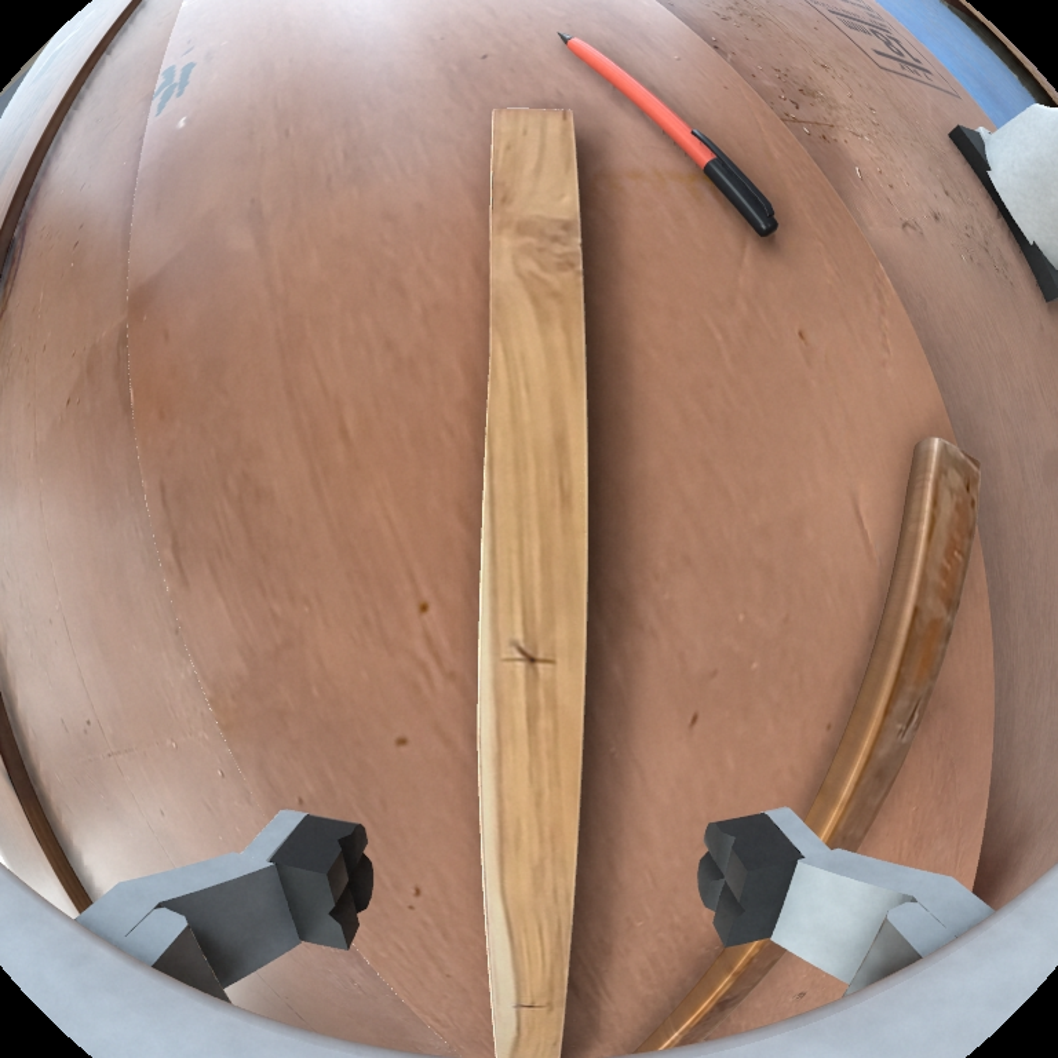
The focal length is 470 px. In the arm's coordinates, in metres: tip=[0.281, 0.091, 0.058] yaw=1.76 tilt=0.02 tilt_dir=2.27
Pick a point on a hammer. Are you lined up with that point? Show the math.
Hammer: pixel (875, 752)
Where the gripper would land: (529, 742)
Error right in the picture ≈ 0.114 m
Error up in the picture ≈ -0.016 m
Picture right, in the arm's axes = (cos(yaw), sin(yaw)) = (cos(1.76), sin(1.76)) = (-0.188, 0.982)
Picture up, in the arm's axes = (-sin(yaw), cos(yaw)) = (-0.982, -0.188)
Move = error right × picture right + error up × picture up = 0.114 × (-0.188, 0.982) + (-0.016) × (-0.982, -0.188) = (-0.006, 0.115) m
Goal = tip + move = (0.281, 0.091) + (-0.006, 0.115) = (0.275, 0.206) m
Distance to move = √((-0.006)² + 0.115²) = 0.115 m
Lined up (within 0.02 m)? 0.115 ≥ 0.02, so no
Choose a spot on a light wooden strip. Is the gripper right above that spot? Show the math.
Light wooden strip: pixel (540, 256)
Where the gripper would land: (529, 742)
Error right in the picture ≈ 0.004 m
Error up in the picture ≈ 0.138 m
Picture right, in the arm's axes = (cos(yaw), sin(yaw)) = (cos(1.76), sin(1.76)) = (-0.188, 0.982)
Picture up, in the arm's axes = (-sin(yaw), cos(yaw)) = (-0.982, -0.188)
Move = error right × picture right + error up × picture up = 0.004 × (-0.188, 0.982) + 0.138 × (-0.982, -0.188) = (-0.136, -0.022) m
Goal = tip + move = (0.281, 0.091) + (-0.136, -0.022) = (0.145, 0.069) m
Distance to move = √((-0.136)² + (-0.022)²) = 0.138 m
Lined up (within 0.02 m)? 0.138 ≥ 0.02, so no
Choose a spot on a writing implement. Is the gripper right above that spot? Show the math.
Writing implement: pixel (712, 157)
Where the gripper would land: (529, 742)
Error right in the picture ≈ 0.068 m
Error up in the picture ≈ 0.196 m
Picture right, in the arm's axes = (cos(yaw), sin(yaw)) = (cos(1.76), sin(1.76)) = (-0.188, 0.982)
Picture up, in the arm's axes = (-sin(yaw), cos(yaw)) = (-0.982, -0.188)
Move = error right × picture right + error up × picture up = 0.068 × (-0.188, 0.982) + 0.196 × (-0.982, -0.188) = (-0.205, 0.030) m
Goal = tip + move = (0.281, 0.091) + (-0.205, 0.030) = (0.076, 0.121) m
Distance to move = √((-0.205)² + 0.030²) = 0.207 m
Lined up (within 0.02 m)? 0.207 ≥ 0.02, so no
